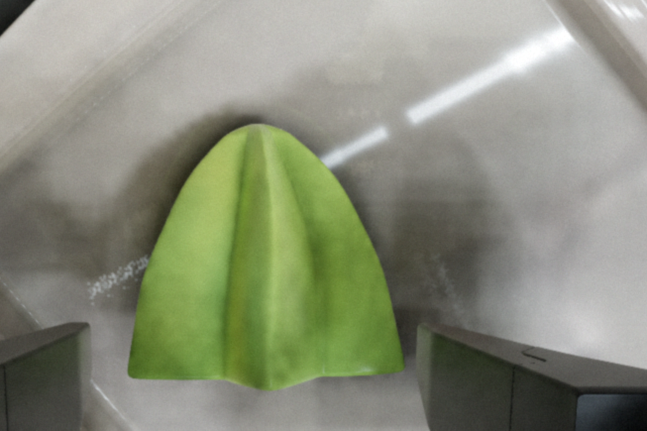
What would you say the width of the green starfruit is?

Maybe 42 mm.

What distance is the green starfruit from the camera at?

Around 189 mm.

